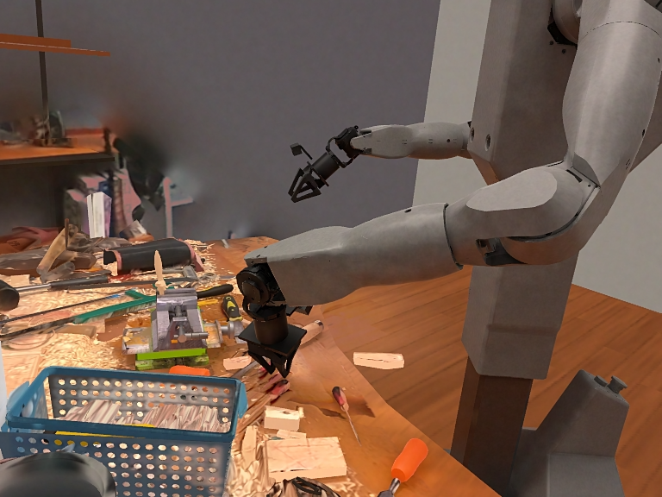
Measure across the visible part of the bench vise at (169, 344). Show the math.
Physical size ≈ 15.6 cm
Opposite edges: (147, 370), (200, 308)
Apparent size = √((200 - 147)² + (370 - 308)²) = 82 px
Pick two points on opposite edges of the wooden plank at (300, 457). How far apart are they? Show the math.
Physical size ≈ 10.4 cm
Opposite edges: (273, 461), (342, 453)
Apparent size = √((342 - 273)² + (461 - 453)²) = 69 px
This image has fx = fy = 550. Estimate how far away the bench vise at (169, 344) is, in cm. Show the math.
Distance from the camera = focal length · physical size / apparent size = 550 · 15.6 / 82 = 104.6 cm
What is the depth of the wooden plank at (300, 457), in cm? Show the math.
Distance from the camera = focal length · physical size / apparent size = 550 · 10.4 / 69 = 82.9 cm
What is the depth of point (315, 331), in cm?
117.4
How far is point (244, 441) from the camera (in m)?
0.836
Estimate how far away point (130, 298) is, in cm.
126.5
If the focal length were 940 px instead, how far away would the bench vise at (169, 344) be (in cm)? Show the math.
Distance from the camera = focal length · physical size / apparent size = 940 · 15.6 / 82 = 178.8 cm
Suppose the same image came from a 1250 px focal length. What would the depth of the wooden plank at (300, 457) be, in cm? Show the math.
Distance from the camera = focal length · physical size / apparent size = 1250 · 10.4 / 69 = 188.4 cm
